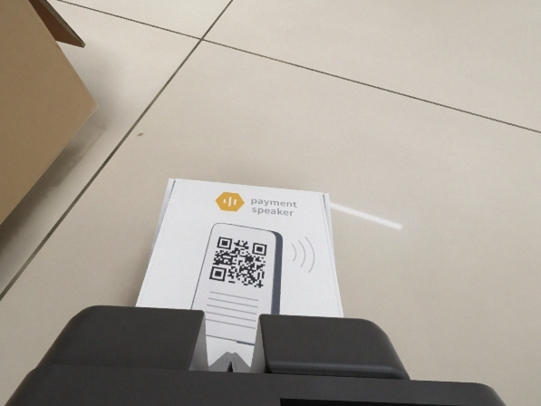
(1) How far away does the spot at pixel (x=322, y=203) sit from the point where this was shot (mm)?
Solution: 241 mm
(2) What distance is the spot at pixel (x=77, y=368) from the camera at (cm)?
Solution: 3.5 cm
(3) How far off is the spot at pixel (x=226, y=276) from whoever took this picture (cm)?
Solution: 18.4 cm
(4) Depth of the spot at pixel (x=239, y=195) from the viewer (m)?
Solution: 0.234 m
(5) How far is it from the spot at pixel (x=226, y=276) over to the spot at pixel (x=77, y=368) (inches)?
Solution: 6.0 in
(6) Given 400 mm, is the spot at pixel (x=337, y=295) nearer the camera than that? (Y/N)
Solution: Y
